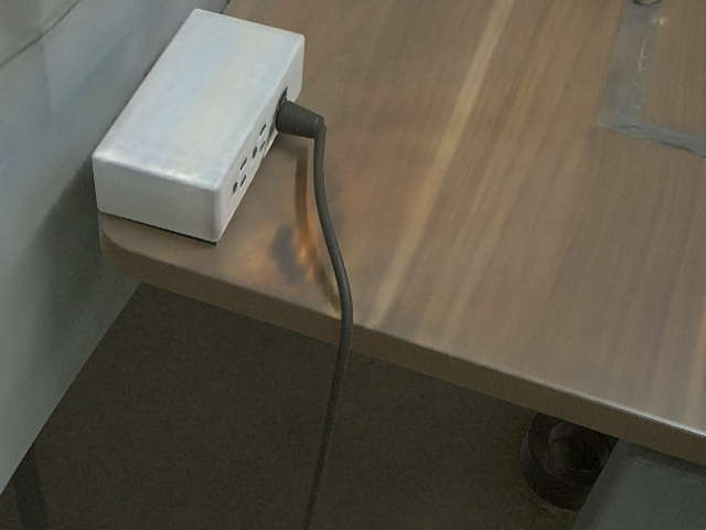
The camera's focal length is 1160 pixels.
- Camera distance of the white power outlet box @ (156, 181)? Round it.
- 61 cm.
- Distance, the surface at (244, 318) to the white power outlet box @ (156, 181)? Round it.
- 110 cm.
- closer to camera: the surface at (298, 35) or the surface at (12, 92)?
- The surface at (12, 92).
- Answer this for the image: the surface at (244, 318) closer to the camera than the surface at (284, 147)? Yes or no?
- No.
- what is distance of the surface at (194, 228) to the camera
Round it.
- 63 cm.
